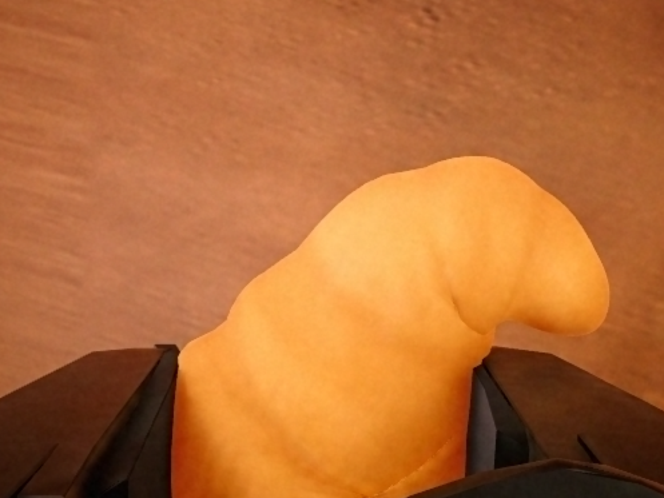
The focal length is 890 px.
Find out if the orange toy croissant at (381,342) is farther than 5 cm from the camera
yes

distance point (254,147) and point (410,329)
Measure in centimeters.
10 cm

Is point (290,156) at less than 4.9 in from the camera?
no

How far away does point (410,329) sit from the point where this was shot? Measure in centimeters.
9 cm

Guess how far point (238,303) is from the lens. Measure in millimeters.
97 mm

